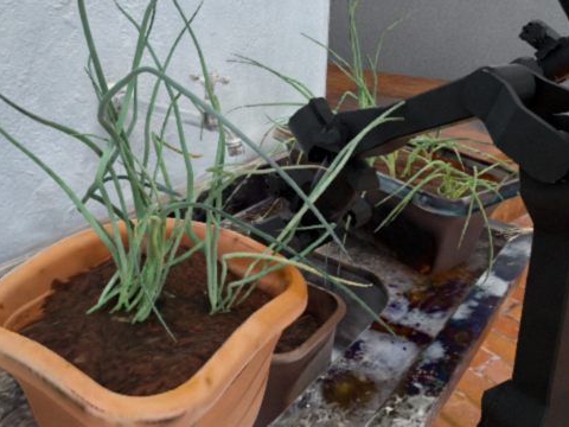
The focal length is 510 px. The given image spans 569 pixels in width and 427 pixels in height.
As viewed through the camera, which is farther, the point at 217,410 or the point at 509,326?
the point at 509,326

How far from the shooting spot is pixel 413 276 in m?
0.926

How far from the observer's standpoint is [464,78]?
43.6 centimetres

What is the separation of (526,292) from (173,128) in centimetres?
68.2

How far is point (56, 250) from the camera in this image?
0.512m

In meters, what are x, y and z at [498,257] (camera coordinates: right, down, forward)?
(0.390, 0.081, 0.958)

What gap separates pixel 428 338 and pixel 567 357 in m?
0.365

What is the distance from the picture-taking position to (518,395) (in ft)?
1.459

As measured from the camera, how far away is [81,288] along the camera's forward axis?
512 mm

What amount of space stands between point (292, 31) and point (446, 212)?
578mm

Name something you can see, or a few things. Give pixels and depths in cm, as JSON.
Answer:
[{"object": "orange square pot", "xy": [191, 327], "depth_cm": 48.3}]

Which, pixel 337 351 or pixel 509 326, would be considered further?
pixel 509 326

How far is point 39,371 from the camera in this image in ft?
1.206

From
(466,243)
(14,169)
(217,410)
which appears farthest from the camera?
(466,243)

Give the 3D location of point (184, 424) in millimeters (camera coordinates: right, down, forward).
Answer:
(-70, 148, 358)

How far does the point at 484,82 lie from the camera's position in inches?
16.29

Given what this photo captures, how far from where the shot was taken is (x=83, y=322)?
1.557 feet

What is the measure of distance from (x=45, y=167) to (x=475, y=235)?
759mm
